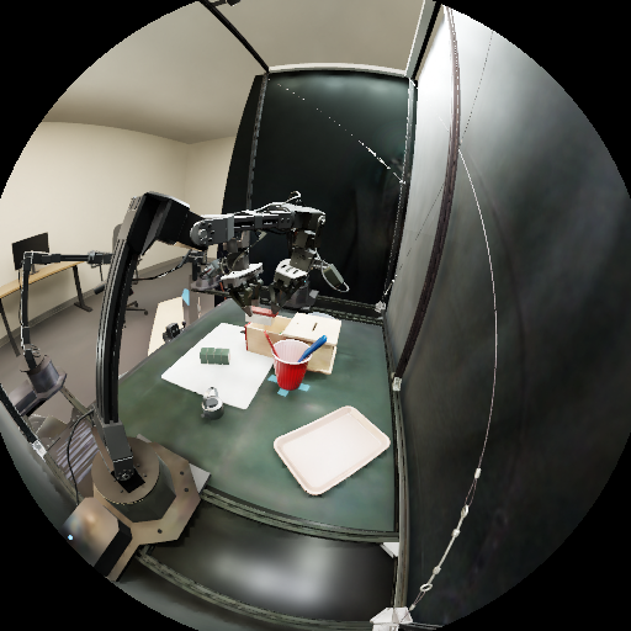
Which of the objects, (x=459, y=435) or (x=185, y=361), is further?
(x=185, y=361)

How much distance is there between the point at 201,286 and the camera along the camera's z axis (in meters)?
1.112

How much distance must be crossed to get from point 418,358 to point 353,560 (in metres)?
0.486

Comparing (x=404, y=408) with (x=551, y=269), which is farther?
(x=404, y=408)

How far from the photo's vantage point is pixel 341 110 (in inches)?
32.28

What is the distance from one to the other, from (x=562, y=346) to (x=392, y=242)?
1.018 meters

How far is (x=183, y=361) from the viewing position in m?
0.605

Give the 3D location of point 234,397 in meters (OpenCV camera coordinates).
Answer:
(-0.198, 0.201, 0.521)

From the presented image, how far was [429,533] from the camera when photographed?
8.56 inches

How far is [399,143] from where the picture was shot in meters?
0.844

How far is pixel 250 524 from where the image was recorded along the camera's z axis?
25.9cm

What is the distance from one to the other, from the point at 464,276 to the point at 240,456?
550mm

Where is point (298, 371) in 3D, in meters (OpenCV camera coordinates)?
(-0.040, 0.134, 0.540)

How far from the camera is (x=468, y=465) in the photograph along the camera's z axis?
217mm

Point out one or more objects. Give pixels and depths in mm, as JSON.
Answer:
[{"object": "red cup", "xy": [285, 370], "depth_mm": 532}, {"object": "silver metal container", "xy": [215, 411], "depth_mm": 440}, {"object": "beige rectangular slab", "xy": [307, 459], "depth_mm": 399}]

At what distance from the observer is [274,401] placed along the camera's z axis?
1.768 feet

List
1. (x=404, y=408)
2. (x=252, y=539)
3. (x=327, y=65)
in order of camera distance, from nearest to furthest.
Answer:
1. (x=252, y=539)
2. (x=404, y=408)
3. (x=327, y=65)

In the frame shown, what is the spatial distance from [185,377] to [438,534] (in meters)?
0.659
